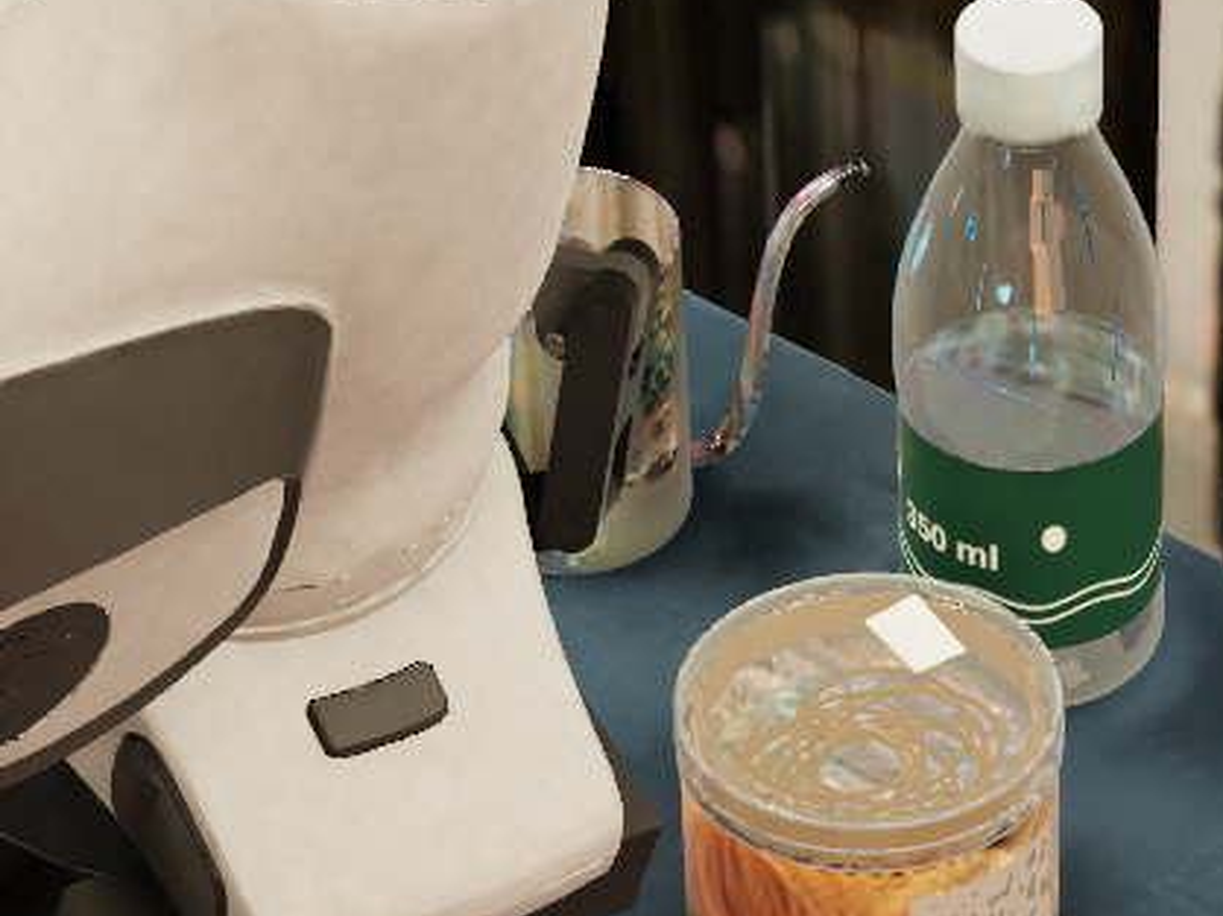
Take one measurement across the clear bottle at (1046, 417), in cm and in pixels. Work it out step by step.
True size ≈ 5.9 cm
Edge pixels: (898, 417), (1163, 417)
Apparent size = 1163 - 898 = 265 px
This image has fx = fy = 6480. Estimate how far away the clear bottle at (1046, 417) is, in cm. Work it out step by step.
Depth = focal length · true size / apparent size = 6480 · 5.9 / 265 = 144.3 cm
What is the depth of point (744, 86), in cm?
168.0
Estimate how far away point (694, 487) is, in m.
1.53
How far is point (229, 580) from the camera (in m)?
0.89
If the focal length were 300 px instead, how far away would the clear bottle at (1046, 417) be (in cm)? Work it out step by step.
Depth = focal length · true size / apparent size = 300 · 5.9 / 265 = 6.7 cm
